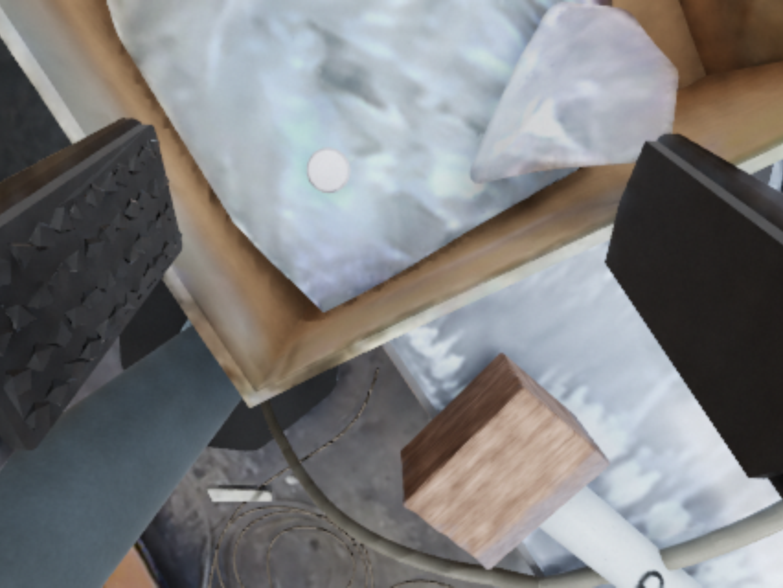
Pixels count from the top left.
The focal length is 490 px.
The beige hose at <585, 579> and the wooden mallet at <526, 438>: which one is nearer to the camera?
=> The wooden mallet
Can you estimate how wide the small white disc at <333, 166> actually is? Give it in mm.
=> 16 mm
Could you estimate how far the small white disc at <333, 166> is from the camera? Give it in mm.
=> 182 mm
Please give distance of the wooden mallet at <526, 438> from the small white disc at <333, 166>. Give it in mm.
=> 161 mm
